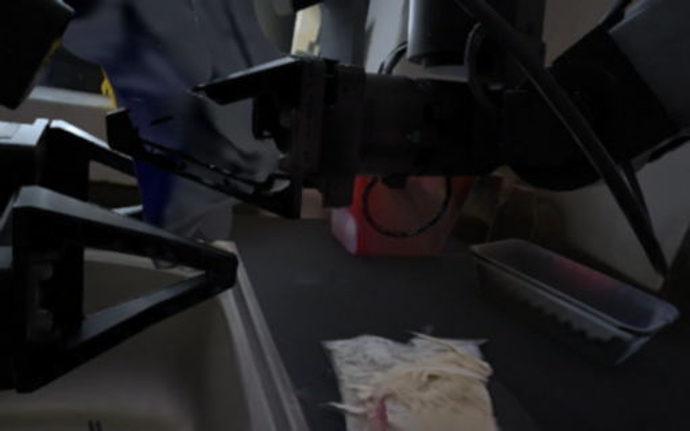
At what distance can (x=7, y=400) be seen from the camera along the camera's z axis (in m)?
0.517

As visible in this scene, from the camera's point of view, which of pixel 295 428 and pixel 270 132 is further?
pixel 295 428

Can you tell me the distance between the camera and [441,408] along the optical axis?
355 mm

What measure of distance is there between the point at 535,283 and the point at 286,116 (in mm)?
424

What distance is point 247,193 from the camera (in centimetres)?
20.7

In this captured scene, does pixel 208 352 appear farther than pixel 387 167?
Yes

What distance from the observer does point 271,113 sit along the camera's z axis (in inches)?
7.84

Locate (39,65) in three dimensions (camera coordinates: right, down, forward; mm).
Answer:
(-105, -52, 159)

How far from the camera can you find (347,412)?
0.339 metres

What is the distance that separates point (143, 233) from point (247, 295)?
32.3cm

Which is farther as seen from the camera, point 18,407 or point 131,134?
point 18,407

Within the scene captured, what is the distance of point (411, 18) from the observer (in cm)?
26.3

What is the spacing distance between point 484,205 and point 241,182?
63.2cm

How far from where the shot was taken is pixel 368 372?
0.384m

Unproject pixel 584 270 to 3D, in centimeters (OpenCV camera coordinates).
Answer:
(31.1, 7.1, 59.8)

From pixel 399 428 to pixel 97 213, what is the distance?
0.262m

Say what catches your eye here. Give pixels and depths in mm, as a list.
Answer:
- clear plastic box (600, 306): 577 mm

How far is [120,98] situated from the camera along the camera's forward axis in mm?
184
